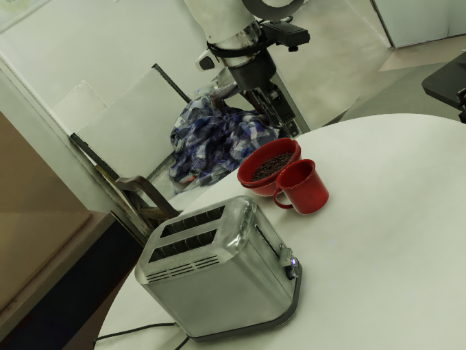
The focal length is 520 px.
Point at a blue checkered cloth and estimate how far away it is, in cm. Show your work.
Location: (194, 156)
Endpoints: (176, 180), (233, 107)
Size in the image = √((233 - 176)² + (180 - 107)²) = 93 px
Physical size ≈ 37.5 cm
Depth = focal length · physical size / size in the image = 520 · 37.5 / 93 = 209.7 cm
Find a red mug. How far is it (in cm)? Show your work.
Location: (302, 187)
Endpoints: (286, 166), (309, 214)
Size in the image = √((309 - 286)² + (214 - 166)²) = 53 px
Physical size ≈ 11.3 cm
Depth = focal length · physical size / size in the image = 520 · 11.3 / 53 = 110.9 cm
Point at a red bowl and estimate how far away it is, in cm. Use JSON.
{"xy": [264, 156], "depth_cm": 127.8}
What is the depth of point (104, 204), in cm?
201.3
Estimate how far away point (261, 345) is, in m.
0.859
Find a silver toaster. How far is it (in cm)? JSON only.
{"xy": [199, 256], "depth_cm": 80.5}
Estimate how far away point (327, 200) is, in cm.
107.1
